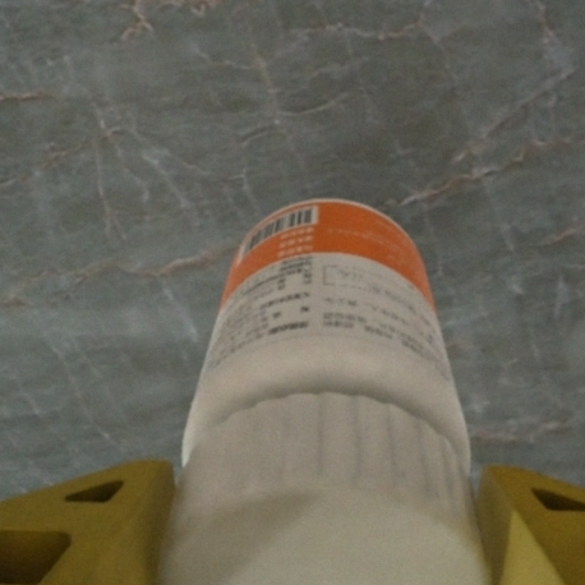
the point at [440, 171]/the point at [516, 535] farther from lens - the point at [440, 171]
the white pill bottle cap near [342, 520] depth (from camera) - 3in
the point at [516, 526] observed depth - 3in
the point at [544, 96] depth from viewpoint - 7in
